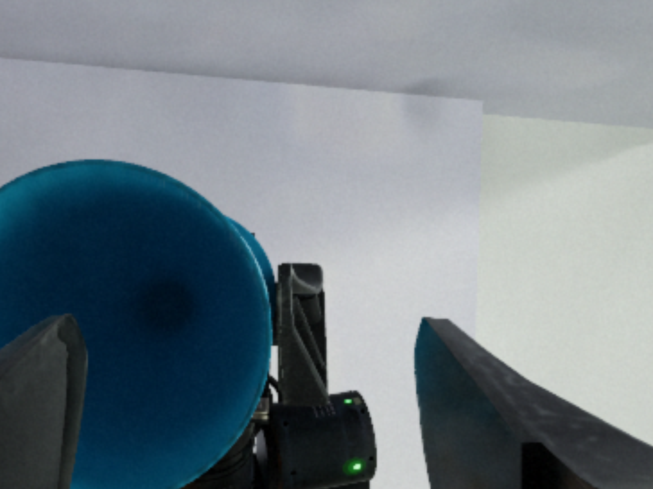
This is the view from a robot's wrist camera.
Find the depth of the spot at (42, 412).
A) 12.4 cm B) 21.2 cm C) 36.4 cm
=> A
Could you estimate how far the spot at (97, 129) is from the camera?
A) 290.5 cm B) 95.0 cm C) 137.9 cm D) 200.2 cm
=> B
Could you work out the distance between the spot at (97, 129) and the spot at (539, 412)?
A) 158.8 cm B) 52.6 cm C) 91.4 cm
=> C
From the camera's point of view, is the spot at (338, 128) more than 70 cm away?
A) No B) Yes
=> B
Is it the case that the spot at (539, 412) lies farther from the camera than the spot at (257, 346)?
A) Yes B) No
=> B
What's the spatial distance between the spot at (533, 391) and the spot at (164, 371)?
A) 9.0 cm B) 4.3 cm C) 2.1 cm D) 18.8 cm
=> D
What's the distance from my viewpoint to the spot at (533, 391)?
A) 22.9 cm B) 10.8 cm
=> B
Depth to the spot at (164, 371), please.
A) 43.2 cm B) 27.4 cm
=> B
